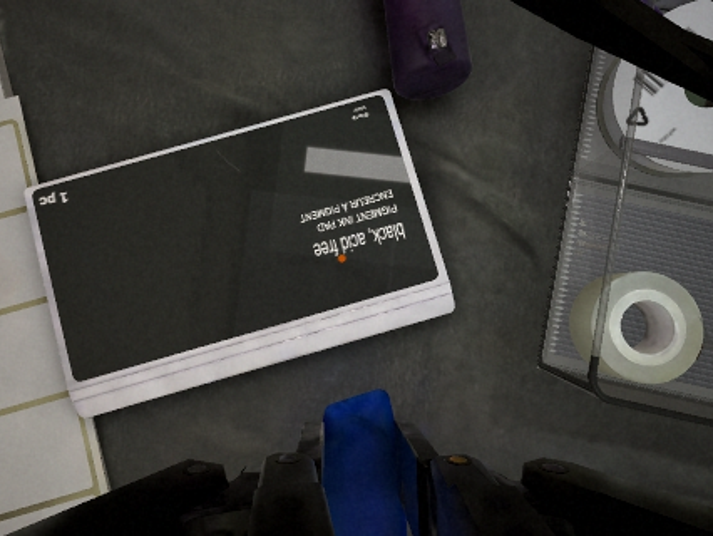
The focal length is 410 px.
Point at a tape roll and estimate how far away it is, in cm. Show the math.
Pixel: (670, 332)
Edges: (655, 383), (671, 279)
Apparent span = sqrt((671 - 655)^2 + (383 - 279)^2) = 105 px
True span: about 5.1 cm
Distance = focal length * true span / apparent span = 410 * 5.1 / 105 = 19.9 cm
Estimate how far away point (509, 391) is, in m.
0.220
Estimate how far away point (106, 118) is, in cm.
23.3
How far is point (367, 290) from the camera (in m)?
0.207
